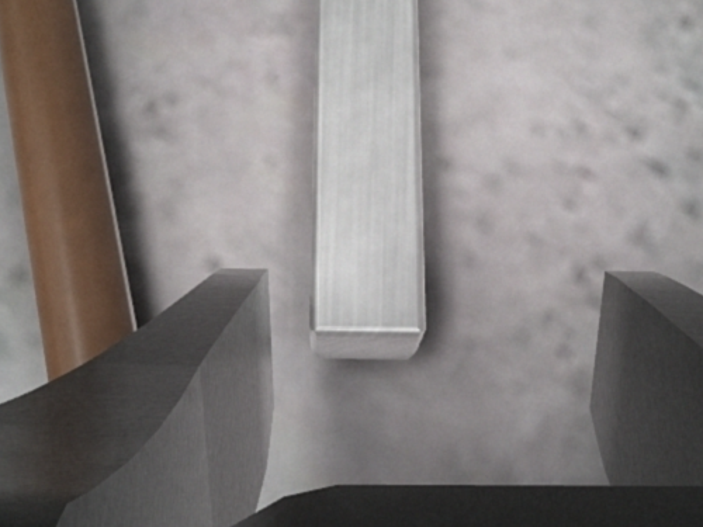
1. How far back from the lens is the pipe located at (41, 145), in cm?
The depth is 15.2 cm.
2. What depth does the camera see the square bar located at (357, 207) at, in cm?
It's about 14.6 cm away.
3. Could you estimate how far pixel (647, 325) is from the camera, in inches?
Depth: 3.8 in.
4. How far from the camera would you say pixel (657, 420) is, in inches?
Looks like 3.8 in.
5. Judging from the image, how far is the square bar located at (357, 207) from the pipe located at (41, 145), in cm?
Somewhere around 5.4 cm.
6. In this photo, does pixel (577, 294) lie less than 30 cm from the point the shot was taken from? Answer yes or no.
Yes.
